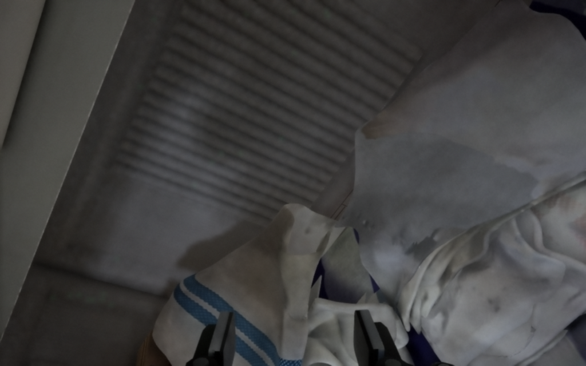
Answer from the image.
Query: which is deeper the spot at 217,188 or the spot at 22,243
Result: the spot at 217,188
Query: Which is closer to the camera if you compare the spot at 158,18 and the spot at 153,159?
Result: the spot at 158,18
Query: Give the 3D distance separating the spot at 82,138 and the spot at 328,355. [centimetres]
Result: approximately 24.1 centimetres
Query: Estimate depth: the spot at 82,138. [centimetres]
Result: approximately 31.4 centimetres
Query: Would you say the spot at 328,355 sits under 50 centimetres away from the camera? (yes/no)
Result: yes
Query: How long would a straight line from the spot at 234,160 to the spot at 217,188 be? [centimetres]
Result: approximately 3.3 centimetres
